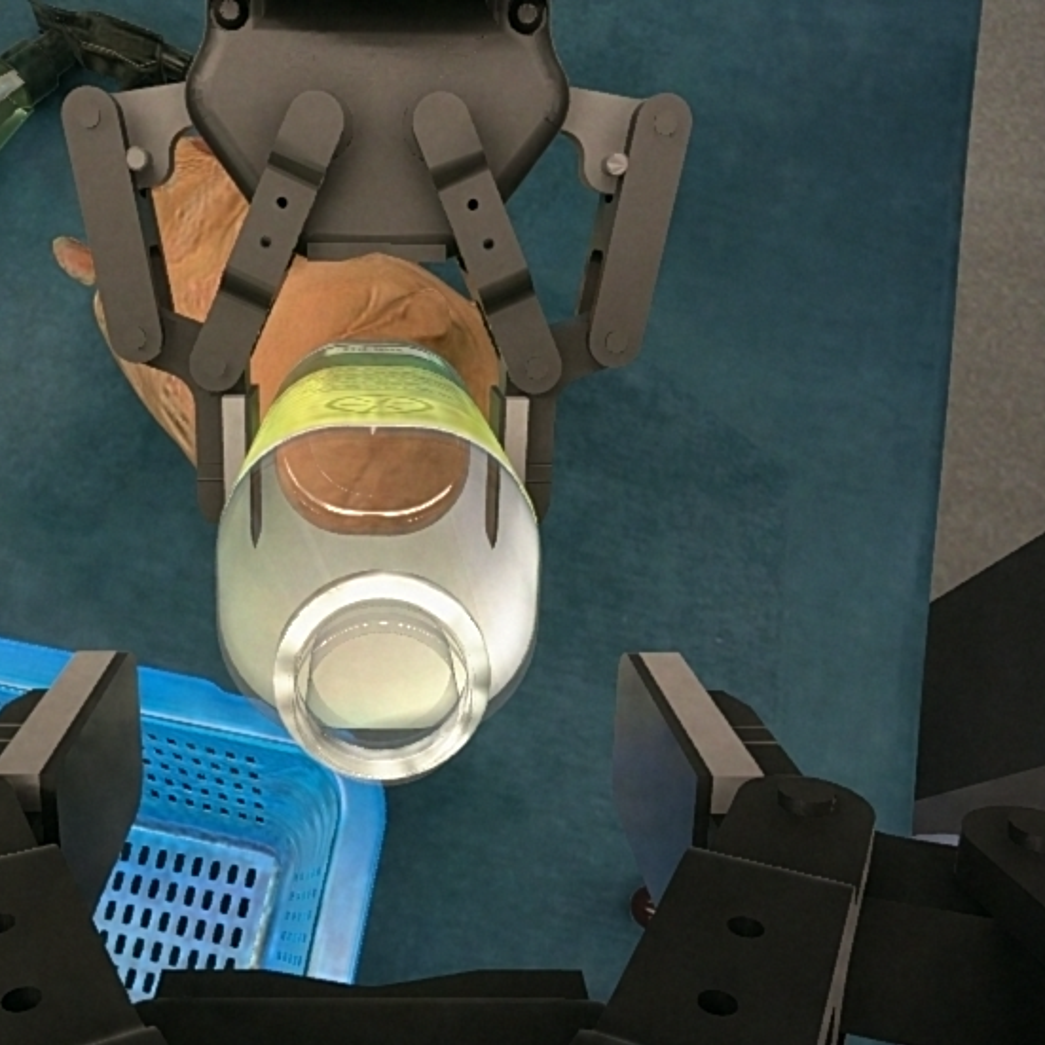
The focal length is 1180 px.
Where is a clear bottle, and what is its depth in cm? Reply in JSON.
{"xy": [346, 602], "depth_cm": 17.1}
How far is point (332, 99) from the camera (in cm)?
24.7
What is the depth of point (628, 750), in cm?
14.6
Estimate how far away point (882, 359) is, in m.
0.574
